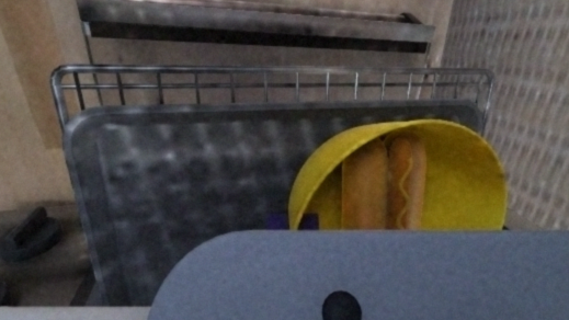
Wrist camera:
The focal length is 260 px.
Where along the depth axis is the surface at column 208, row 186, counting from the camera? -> 0.161 metres.
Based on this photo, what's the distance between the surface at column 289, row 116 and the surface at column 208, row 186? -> 0.066 metres.
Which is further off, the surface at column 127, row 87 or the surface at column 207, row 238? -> The surface at column 207, row 238.
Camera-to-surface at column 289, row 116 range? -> 0.153 metres.
